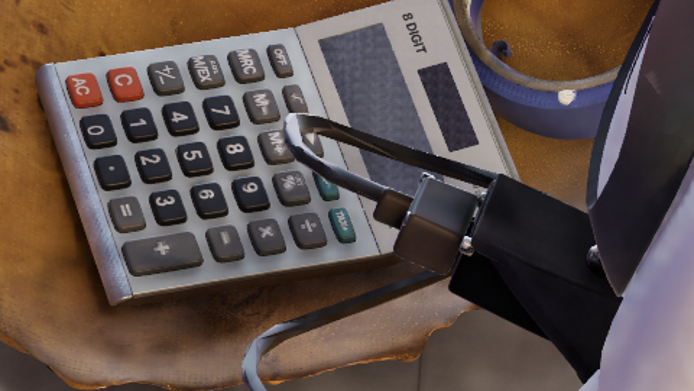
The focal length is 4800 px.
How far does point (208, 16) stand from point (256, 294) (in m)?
0.120

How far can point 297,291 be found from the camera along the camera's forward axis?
1.541 m

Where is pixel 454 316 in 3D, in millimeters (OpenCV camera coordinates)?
(34, 38, 1514)

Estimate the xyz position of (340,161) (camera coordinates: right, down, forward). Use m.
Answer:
(-0.002, -0.011, 1.561)

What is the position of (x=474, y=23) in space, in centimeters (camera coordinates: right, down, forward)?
(4.3, -5.8, 161.3)

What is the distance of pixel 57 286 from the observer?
60.30 inches

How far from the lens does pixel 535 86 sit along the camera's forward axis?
1584 mm

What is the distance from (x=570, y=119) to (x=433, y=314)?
0.341 feet

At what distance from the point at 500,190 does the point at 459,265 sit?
2.4 centimetres

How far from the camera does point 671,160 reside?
112.0cm

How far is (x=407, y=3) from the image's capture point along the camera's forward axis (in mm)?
1598

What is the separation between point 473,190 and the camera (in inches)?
61.07

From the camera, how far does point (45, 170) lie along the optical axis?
5.107 ft

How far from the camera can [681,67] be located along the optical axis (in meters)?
1.131

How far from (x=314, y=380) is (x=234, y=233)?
0.057m

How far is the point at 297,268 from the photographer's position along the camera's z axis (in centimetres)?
153.1
